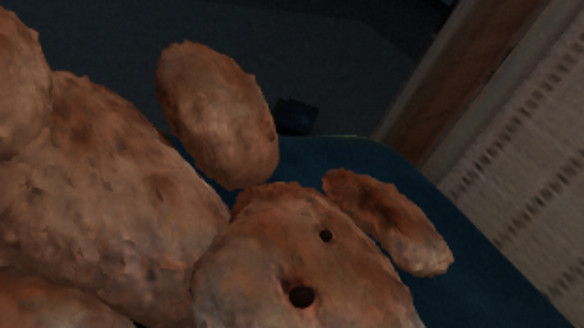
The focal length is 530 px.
(1) Estimate the camera's range to pixel 461,231. Tell me briefly.
Solution: 55.0 centimetres.
(2) What is the distance between the camera and pixel 502,248? Tell me briefly.
Solution: It's roughly 62.4 centimetres from the lens.
(3) is pixel 201,302 nearer to camera compared to pixel 169,100
(Y/N)
Solution: Y.
(4) Measure pixel 53,107 to pixel 169,100, straight line. Tell me briefly.
Solution: 6.8 centimetres or so.
(5) How much extra distance from the camera does pixel 419,310 have compared with pixel 226,255? Tell me briefly.
Solution: 18.1 centimetres farther.
(6) Where along the depth axis is pixel 53,107, counting from the camera? Tell me briefly.
Solution: Roughly 26.5 centimetres.
